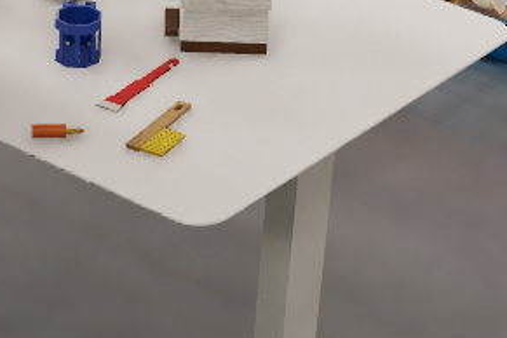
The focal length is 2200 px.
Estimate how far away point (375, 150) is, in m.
3.894
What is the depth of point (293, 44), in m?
2.475
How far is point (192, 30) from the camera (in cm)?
243.7
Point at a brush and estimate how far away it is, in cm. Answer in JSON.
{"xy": [157, 145], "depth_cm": 226.8}
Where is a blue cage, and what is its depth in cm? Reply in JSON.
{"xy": [75, 30], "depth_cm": 239.1}
